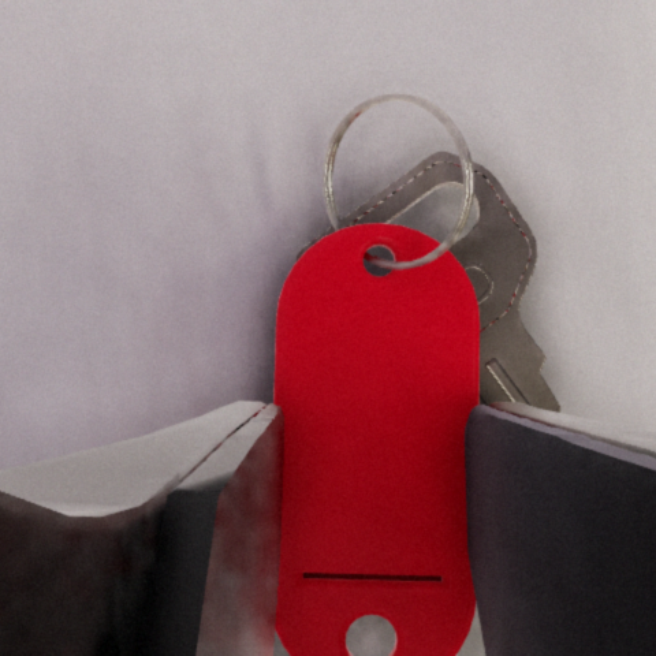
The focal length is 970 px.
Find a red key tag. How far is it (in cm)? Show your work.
Position in the image: (379, 343)
Edge pixels: (274, 374), (541, 374)
Apparent size = 541 - 274 = 267 px
True size ≈ 2.9 cm
Depth = focal length × true size / apparent size = 970 × 2.9 / 267 = 10.5 cm
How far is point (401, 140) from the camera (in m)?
0.12
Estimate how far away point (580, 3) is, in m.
0.12
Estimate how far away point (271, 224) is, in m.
0.12
